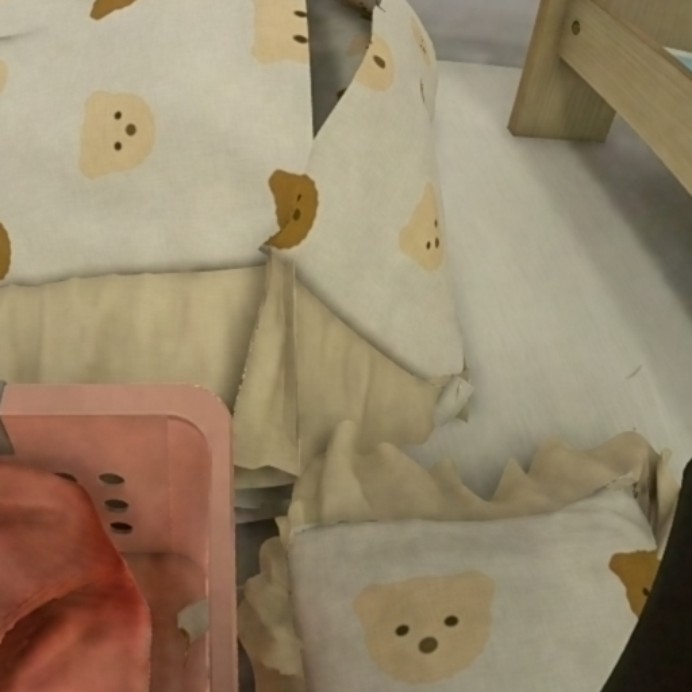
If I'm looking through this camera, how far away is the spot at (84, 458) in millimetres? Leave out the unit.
169
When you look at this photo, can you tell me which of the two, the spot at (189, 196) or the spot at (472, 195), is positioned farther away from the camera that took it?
spot at (472, 195)
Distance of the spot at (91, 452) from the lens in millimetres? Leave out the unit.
167
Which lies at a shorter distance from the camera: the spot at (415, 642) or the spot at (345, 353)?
spot at (415, 642)
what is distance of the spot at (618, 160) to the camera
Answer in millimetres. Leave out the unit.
449
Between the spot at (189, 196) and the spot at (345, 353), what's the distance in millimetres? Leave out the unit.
87
